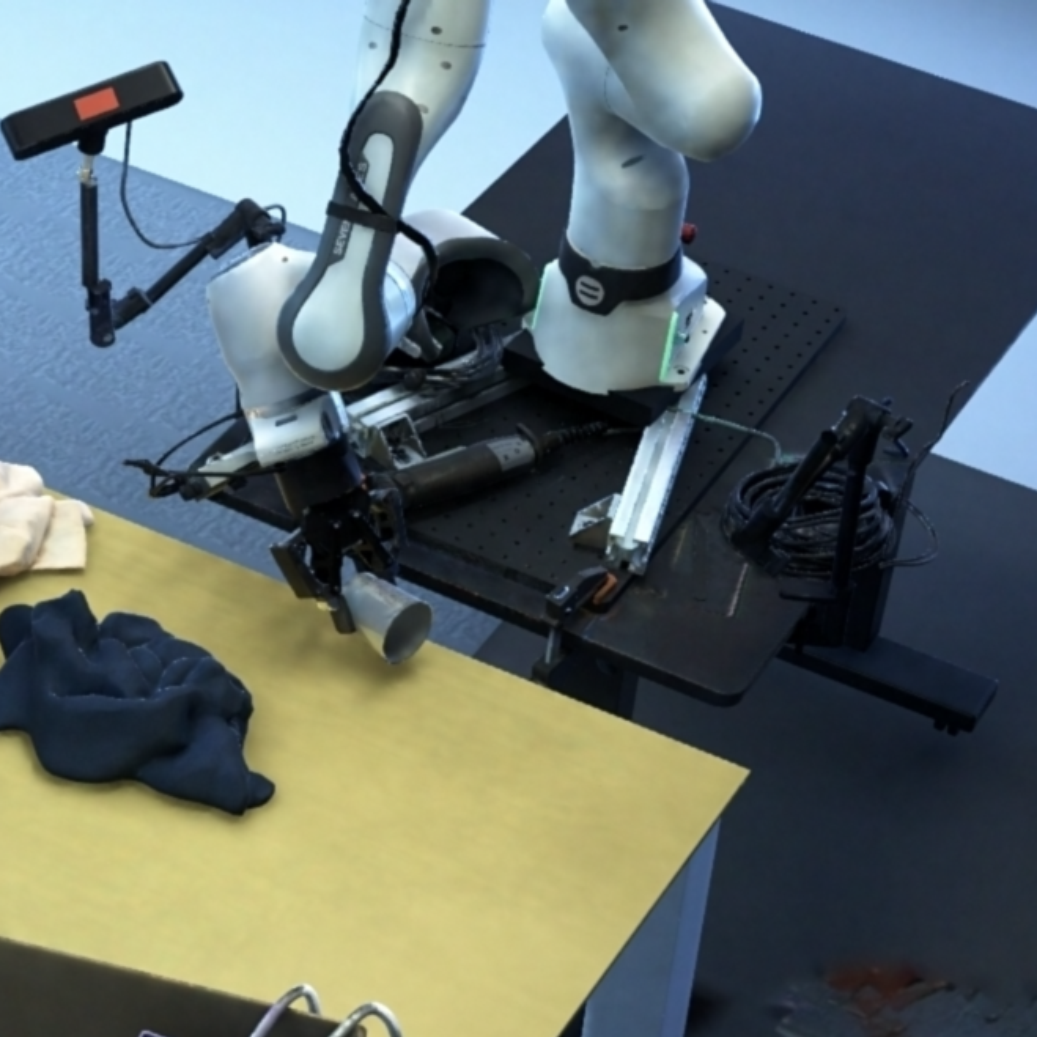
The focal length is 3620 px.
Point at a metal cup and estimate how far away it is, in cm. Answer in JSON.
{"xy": [387, 605], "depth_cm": 327.5}
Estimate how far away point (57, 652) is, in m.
3.199
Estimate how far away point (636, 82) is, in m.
3.353
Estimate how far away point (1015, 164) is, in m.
4.129
